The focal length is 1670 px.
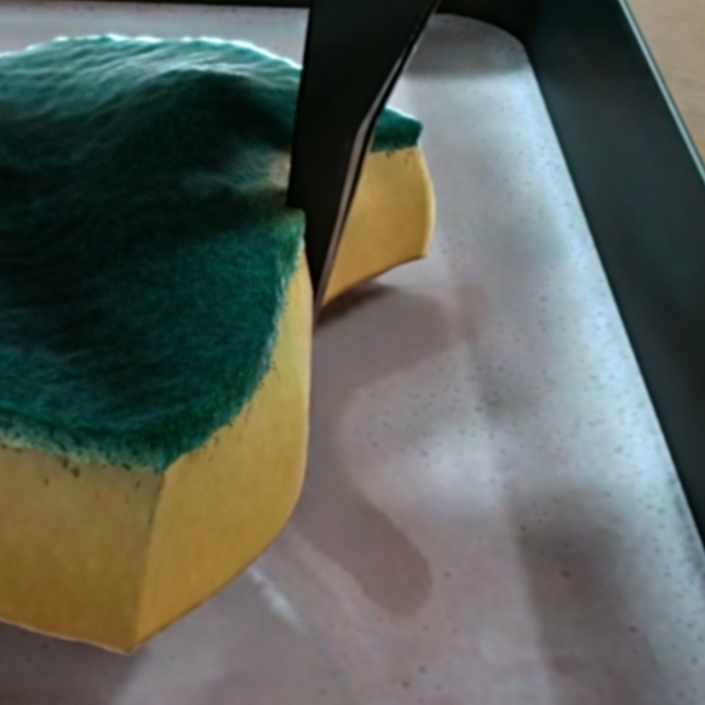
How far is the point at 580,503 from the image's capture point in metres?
0.230

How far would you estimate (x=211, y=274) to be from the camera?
0.607ft

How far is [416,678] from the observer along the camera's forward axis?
203mm

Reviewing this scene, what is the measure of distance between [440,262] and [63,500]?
12.1 cm

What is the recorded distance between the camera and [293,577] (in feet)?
0.705

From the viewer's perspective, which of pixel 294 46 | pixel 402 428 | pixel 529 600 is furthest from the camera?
pixel 294 46

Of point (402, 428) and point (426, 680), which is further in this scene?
point (402, 428)

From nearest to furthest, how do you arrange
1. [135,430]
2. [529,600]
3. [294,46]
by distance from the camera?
[135,430]
[529,600]
[294,46]

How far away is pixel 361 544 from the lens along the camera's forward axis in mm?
221

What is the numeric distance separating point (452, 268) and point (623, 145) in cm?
3.4

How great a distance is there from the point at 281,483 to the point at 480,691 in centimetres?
3.8

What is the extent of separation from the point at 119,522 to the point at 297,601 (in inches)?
2.04

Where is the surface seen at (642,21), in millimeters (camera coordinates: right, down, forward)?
(67, -77, 382)

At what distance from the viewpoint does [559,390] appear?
0.249m

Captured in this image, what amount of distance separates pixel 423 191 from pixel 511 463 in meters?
0.047

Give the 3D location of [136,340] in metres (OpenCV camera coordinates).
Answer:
(-0.022, -0.001, 0.174)

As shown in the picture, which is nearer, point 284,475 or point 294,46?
point 284,475

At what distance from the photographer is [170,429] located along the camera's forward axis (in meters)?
0.161

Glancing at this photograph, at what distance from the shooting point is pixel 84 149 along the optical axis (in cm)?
22.2

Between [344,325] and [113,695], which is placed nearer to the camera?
[113,695]

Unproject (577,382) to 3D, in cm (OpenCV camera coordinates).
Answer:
(3.4, 0.4, 25.1)

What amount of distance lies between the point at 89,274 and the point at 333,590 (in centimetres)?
5.4

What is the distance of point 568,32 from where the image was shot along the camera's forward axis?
30.8 cm
